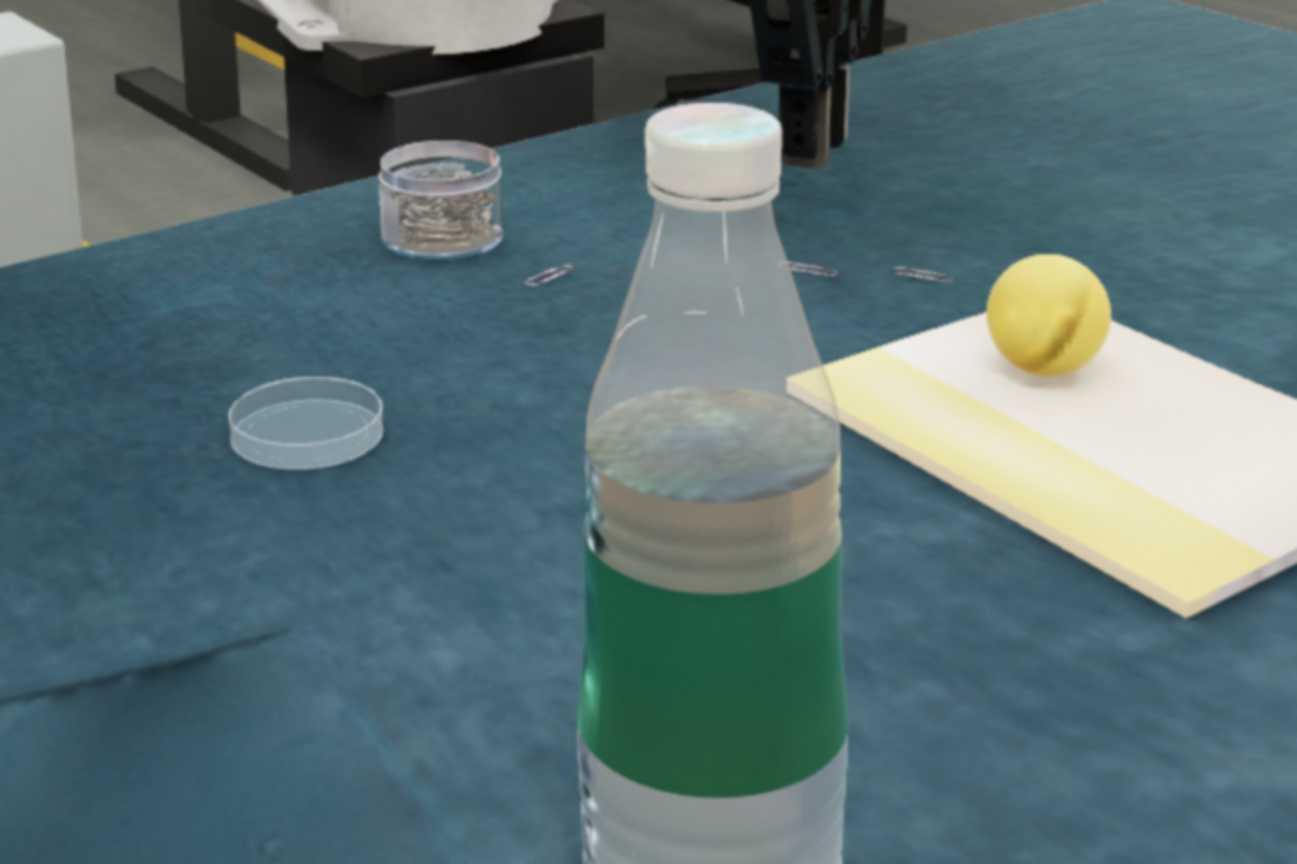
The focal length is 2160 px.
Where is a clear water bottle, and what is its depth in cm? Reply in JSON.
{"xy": [745, 527], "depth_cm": 49.8}
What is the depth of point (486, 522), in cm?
77.5
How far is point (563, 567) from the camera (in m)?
0.745
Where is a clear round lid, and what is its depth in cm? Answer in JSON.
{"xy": [262, 419], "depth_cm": 84.9}
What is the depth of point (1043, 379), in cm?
86.7
